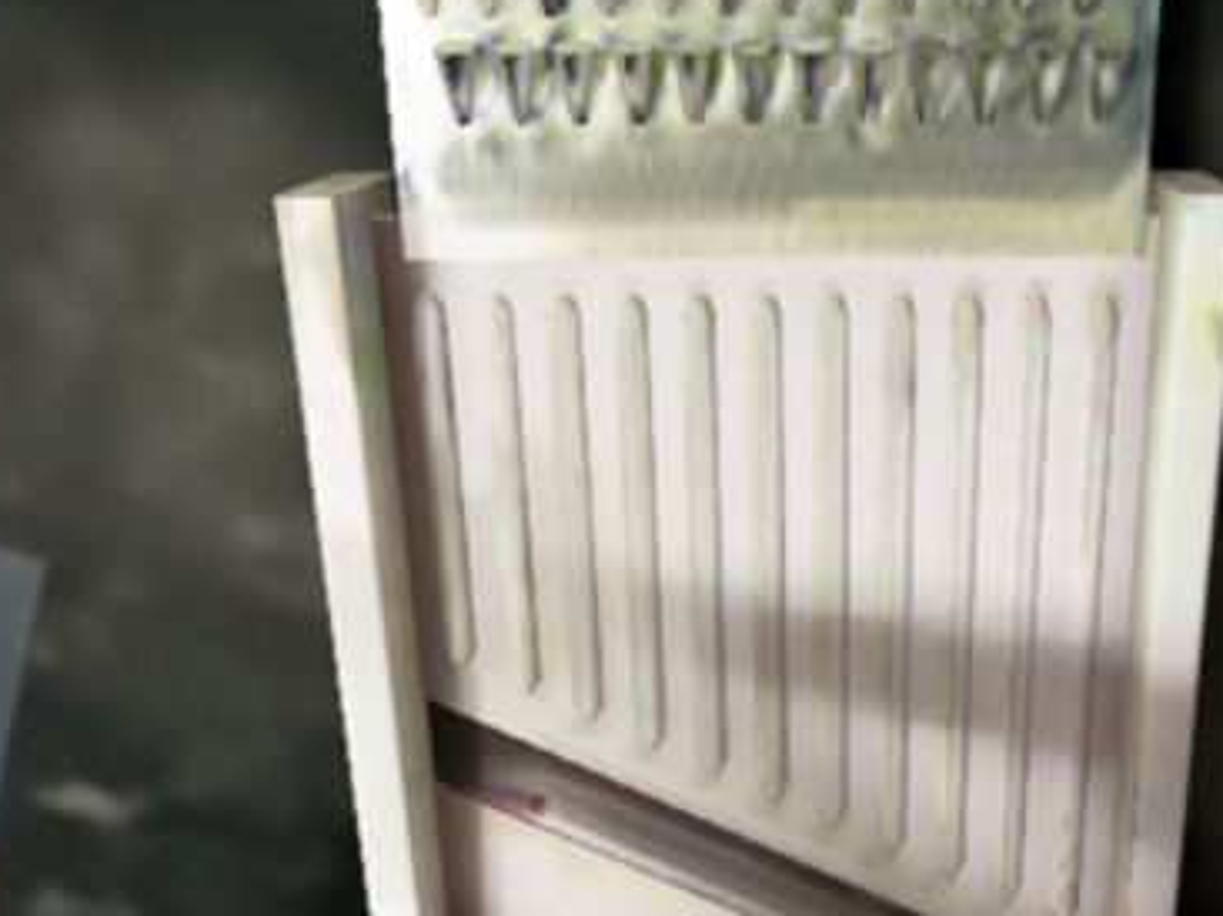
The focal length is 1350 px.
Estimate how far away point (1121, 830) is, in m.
0.143
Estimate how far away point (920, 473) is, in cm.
13.3
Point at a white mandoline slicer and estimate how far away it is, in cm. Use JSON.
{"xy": [710, 697], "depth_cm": 14.1}
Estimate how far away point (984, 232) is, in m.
0.123
